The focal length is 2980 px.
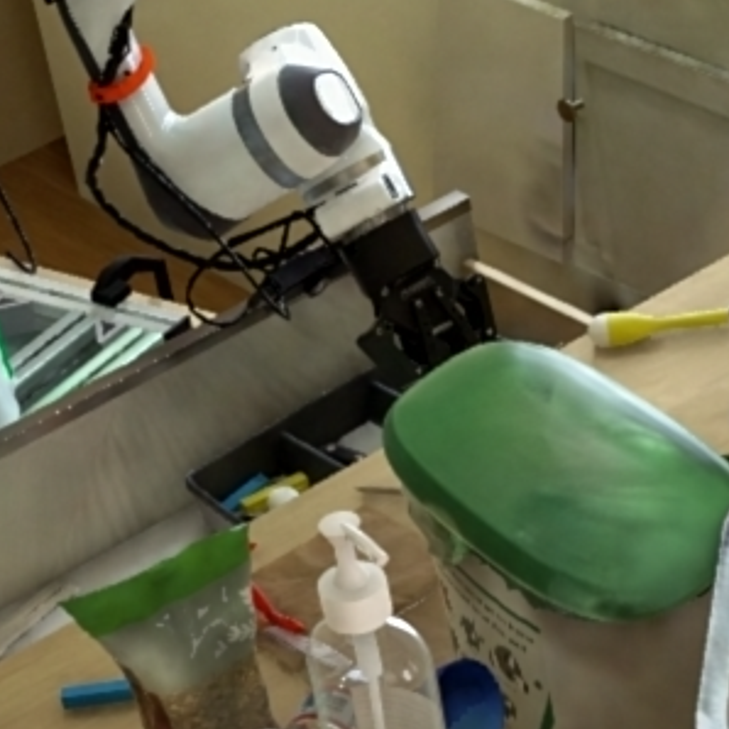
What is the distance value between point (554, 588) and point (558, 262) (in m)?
1.865

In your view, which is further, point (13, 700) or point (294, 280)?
point (294, 280)

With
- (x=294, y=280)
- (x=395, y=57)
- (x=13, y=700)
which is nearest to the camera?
(x=13, y=700)

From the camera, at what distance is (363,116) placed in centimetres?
249.9

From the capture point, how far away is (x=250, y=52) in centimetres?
248.8

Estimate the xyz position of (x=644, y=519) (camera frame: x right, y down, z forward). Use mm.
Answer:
(172, 95, 1846)

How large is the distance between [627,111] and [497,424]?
1.492 m

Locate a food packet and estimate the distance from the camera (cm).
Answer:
(194,629), 194.7 cm

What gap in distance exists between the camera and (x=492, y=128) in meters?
3.639

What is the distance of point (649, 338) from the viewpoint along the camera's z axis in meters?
2.451

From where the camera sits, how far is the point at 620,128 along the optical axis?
11.205ft

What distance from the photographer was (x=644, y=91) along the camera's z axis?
3343mm

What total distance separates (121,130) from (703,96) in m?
1.011

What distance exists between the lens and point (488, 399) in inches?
77.66

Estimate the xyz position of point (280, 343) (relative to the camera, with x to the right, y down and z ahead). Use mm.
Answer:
(-76, -19, 2699)

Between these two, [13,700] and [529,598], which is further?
[13,700]

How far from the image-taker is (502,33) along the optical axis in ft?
11.569

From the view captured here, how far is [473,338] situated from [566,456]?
62.9cm
